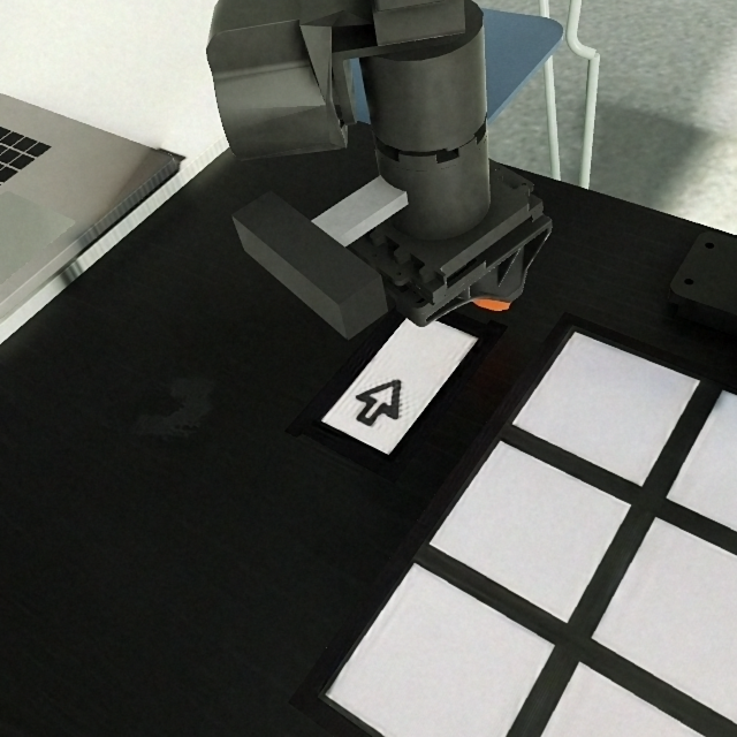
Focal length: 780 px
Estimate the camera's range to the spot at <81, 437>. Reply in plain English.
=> The range from the camera to the spot at <81, 437> is 53 cm.
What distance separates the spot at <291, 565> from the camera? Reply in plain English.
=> Measured from the camera, the spot at <291, 565> is 45 cm away.
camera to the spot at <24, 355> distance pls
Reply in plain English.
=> Relative to the camera, the spot at <24, 355> sits at a depth of 58 cm.
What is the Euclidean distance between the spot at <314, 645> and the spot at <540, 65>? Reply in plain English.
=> Straight-line distance, the spot at <314, 645> to the spot at <540, 65>: 105 cm.
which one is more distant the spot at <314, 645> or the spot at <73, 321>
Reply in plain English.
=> Of the spot at <314, 645> and the spot at <73, 321>, the more remote from the camera is the spot at <73, 321>.
